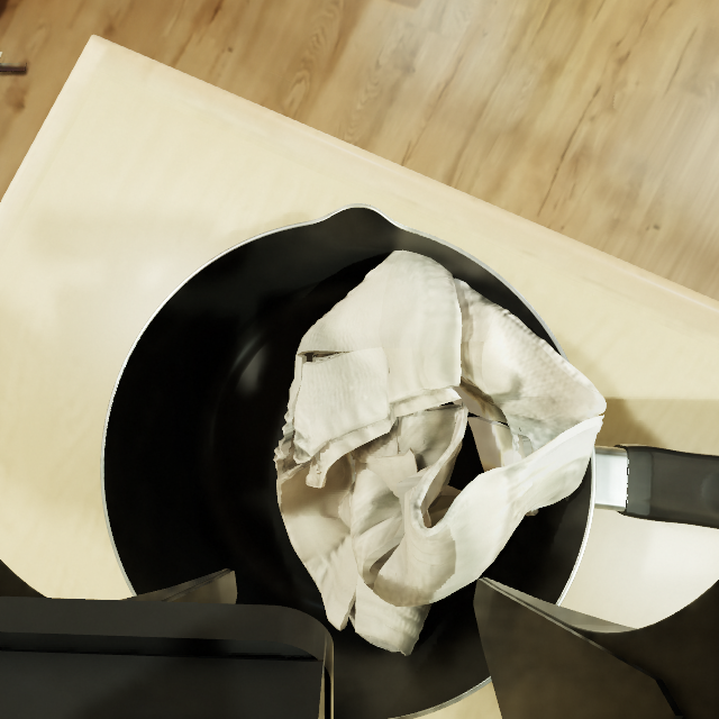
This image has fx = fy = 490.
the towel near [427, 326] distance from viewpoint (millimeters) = 202
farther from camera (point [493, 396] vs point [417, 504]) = point [493, 396]
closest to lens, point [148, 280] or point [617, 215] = point [148, 280]
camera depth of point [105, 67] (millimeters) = 337
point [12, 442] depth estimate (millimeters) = 317
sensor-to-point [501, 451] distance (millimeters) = 235
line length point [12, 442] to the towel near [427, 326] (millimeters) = 285
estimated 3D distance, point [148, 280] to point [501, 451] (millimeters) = 239
